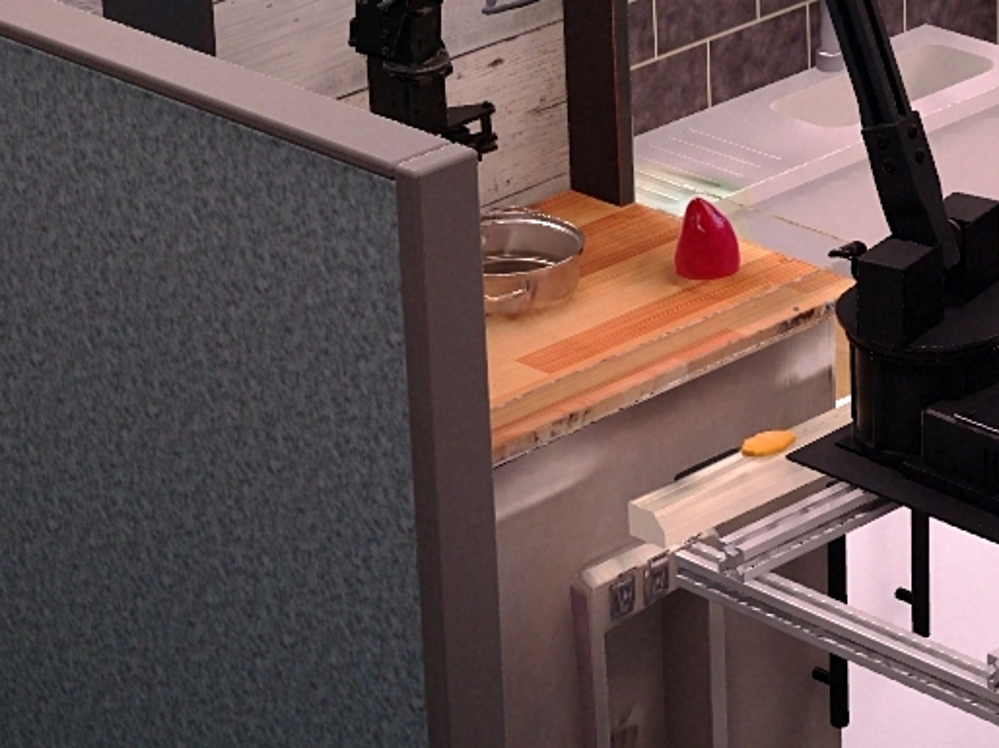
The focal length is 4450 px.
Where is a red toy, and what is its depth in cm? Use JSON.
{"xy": [702, 251], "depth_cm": 274.7}
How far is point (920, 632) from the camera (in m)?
2.924
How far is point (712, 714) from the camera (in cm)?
275.9
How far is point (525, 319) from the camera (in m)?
2.712
